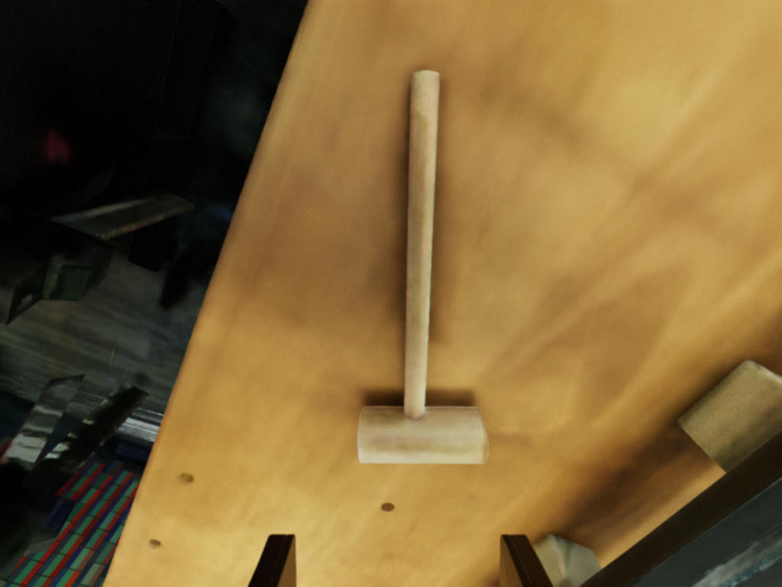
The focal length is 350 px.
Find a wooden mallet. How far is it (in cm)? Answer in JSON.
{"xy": [390, 439], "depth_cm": 17.1}
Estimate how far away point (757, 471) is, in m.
0.149
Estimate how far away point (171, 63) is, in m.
0.664
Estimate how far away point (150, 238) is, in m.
0.806
